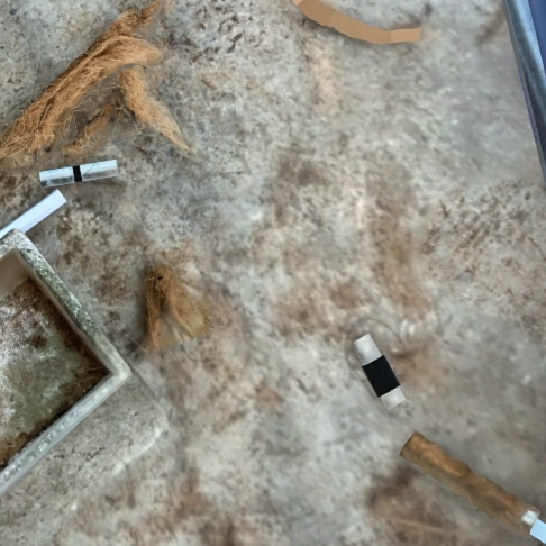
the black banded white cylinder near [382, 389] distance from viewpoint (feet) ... 7
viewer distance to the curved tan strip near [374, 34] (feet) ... 7
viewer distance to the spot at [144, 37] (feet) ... 7
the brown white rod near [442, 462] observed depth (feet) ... 7
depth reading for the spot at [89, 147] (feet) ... 7
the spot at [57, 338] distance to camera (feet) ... 7
